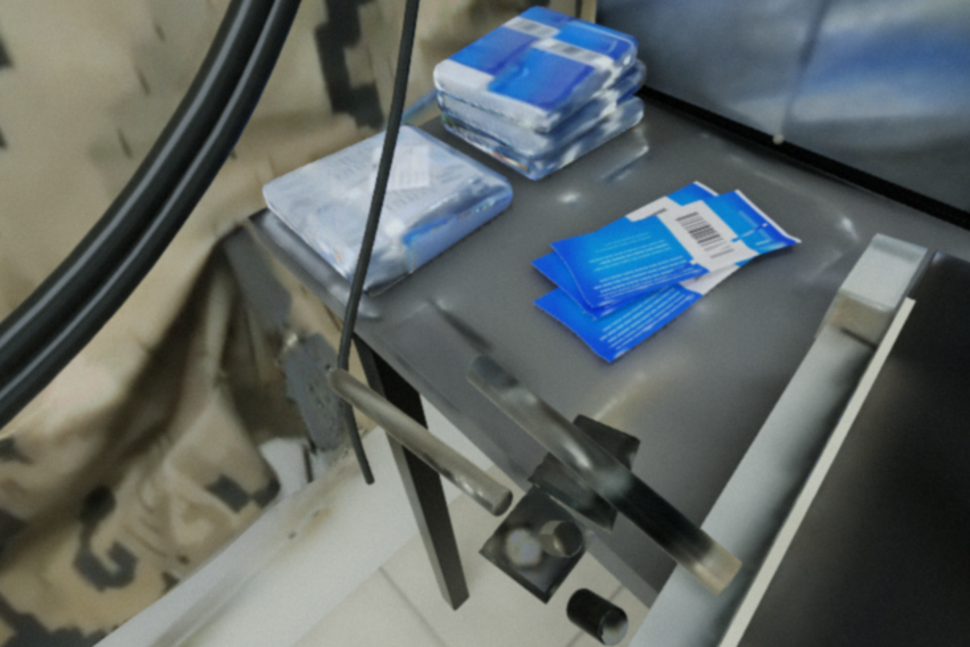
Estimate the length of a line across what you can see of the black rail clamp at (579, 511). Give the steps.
Actual span: about 5.1 cm
Opposite edges: (533, 595), (624, 432)
Span in the image = sqrt((624 - 533)^2 + (595 - 432)^2) = 187 px
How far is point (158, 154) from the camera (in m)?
0.18
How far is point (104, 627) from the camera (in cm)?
50.7
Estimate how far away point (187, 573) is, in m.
0.54
